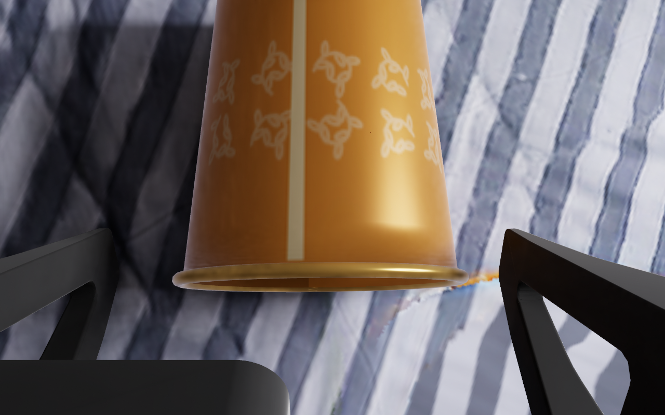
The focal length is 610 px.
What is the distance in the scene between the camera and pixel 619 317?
3.68 inches

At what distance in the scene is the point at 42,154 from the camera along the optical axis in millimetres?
177

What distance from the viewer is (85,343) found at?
0.437 feet

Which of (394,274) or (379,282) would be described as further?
(379,282)

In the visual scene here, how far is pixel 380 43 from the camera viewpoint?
0.14 metres

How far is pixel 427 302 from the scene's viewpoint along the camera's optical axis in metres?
0.19

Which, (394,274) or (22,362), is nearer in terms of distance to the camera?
(22,362)

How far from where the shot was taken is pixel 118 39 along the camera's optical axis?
0.599 ft

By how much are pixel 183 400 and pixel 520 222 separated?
155 mm

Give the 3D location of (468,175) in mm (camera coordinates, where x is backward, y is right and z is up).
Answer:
(-198, 44, 10)

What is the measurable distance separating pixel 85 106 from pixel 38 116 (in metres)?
0.01

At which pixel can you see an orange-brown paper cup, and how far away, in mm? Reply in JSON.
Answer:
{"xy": [316, 181], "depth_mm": 123}

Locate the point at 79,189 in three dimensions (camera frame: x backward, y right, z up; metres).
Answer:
(-0.179, -0.074, 0.005)

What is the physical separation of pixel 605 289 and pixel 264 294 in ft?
0.36

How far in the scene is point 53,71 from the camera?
0.18 m

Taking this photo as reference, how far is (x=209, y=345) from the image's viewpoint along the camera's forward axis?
181 mm

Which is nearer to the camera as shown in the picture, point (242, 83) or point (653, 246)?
point (242, 83)

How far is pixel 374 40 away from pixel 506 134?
8.1cm
